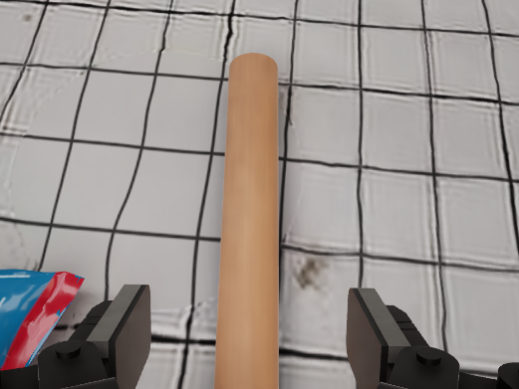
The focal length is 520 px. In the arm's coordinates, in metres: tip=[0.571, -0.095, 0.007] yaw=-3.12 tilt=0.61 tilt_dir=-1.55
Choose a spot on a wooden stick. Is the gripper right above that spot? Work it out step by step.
Wooden stick: at (255, 270)
Where the gripper would land: (248, 345)
Error right in the picture: about 0.003 m
Error up in the picture: about 0.031 m
Picture right, in the arm's axes = (cos(yaw), sin(yaw)) = (cos(-3.12), sin(-3.12)) = (-1.000, -0.022)
Picture up, in the arm's axes = (-sin(yaw), cos(yaw)) = (0.022, -1.000)
Move = error right * picture right + error up * picture up = 0.003 * (-1.000, -0.022) + 0.031 * (0.022, -1.000) = (-0.002, -0.031) m
Target = tip + move = (0.571, -0.095) + (-0.002, -0.031) = (0.569, -0.126) m
Distance to move = sqrt((-0.002)^2 + (-0.031)^2) = 0.031 m
Lined up (within 0.02 m)? 0.031 >= 0.02, so no
